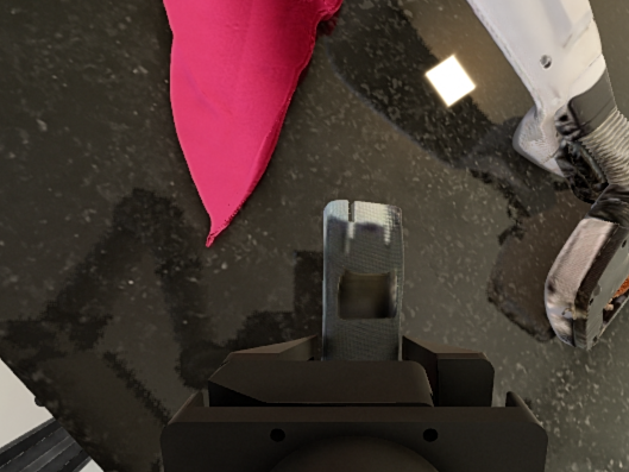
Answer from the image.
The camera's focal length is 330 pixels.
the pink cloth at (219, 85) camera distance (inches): 11.2
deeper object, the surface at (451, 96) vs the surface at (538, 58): surface at (451, 96)
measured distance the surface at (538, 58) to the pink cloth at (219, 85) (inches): 10.1
